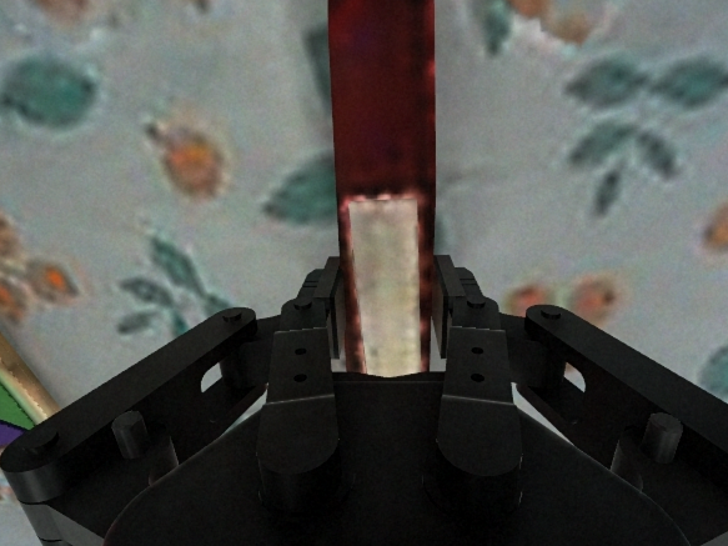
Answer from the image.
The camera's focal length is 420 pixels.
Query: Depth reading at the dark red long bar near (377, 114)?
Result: 12.1 cm
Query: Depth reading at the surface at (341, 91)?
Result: 12.0 cm
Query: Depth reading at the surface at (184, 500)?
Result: 6.3 cm
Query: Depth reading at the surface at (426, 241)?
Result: 13.6 cm
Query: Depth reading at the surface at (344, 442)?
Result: 7.2 cm
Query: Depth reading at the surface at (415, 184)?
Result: 12.9 cm
